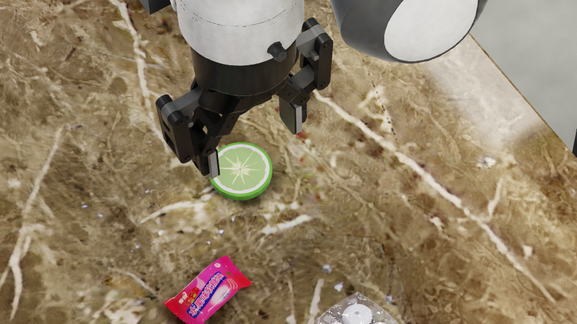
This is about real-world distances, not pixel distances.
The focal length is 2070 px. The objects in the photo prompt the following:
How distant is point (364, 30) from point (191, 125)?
0.751ft

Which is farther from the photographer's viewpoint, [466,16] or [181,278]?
[181,278]

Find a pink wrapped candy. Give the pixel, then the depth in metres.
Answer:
(224, 274), 1.568 metres

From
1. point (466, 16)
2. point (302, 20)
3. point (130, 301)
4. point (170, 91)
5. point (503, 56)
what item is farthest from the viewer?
point (503, 56)

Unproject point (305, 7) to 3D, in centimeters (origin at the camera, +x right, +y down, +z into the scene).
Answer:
(1.4, -12.8, 171.3)

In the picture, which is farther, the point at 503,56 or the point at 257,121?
the point at 503,56

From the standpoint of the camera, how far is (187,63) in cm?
168.5

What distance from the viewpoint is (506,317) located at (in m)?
1.558

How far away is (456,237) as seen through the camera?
159.6 centimetres

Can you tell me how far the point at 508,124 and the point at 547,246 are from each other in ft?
0.376

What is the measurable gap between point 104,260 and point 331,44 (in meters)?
0.248

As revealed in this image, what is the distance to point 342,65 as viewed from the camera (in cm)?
168.2

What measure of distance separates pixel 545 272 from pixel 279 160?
0.747ft

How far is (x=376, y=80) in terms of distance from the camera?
5.492ft

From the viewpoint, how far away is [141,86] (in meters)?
1.673

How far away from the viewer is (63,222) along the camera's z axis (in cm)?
160.7

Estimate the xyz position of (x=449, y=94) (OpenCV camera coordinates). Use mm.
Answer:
(130, -55, 1666)

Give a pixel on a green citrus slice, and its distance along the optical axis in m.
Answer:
(236,181), 1.615 m

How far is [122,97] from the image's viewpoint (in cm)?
166.8
